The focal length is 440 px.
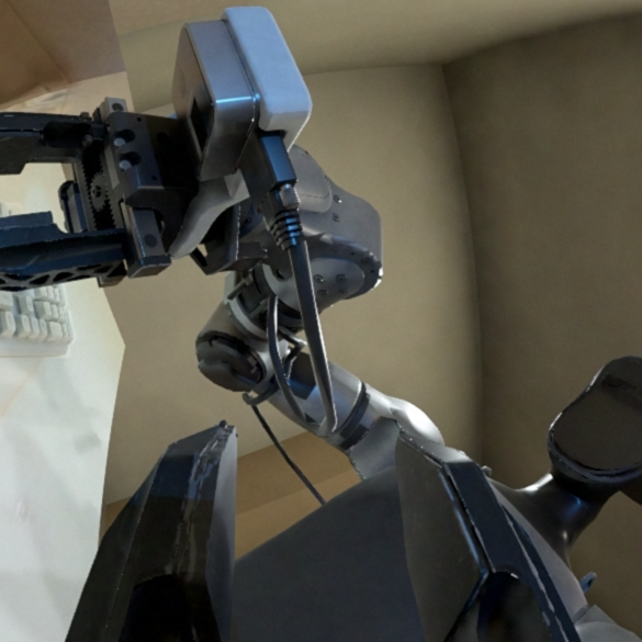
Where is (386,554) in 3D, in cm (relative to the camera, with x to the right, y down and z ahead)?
(4.3, 14.2, 23.9)

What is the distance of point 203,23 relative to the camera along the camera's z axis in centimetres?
10.6

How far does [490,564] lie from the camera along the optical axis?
1.95 inches

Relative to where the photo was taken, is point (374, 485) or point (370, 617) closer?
point (370, 617)

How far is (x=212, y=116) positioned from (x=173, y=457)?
3.41 inches

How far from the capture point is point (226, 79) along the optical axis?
0.343 ft

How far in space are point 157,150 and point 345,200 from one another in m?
0.128

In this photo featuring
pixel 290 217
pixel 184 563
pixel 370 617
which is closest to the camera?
pixel 184 563

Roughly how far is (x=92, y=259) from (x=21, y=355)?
22.2cm

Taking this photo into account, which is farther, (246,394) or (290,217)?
(246,394)

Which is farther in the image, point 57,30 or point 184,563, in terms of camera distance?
point 57,30

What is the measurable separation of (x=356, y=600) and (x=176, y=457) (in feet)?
0.697

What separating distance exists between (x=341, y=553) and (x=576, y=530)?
0.187 meters

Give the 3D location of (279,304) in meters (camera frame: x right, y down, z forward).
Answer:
(-0.027, -0.011, 0.281)

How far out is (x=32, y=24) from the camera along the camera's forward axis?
8.59 inches

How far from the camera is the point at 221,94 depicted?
0.103 meters

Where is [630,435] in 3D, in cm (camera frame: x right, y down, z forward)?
(23.9, 7.7, 26.8)

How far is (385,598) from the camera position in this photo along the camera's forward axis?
21.2cm

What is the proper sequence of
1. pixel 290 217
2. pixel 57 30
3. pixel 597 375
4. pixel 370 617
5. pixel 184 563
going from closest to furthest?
1. pixel 184 563
2. pixel 290 217
3. pixel 370 617
4. pixel 57 30
5. pixel 597 375

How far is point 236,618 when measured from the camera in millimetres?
241

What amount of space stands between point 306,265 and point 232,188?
47 millimetres

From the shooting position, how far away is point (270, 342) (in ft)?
0.779

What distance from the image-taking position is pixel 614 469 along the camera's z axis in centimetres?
25.2
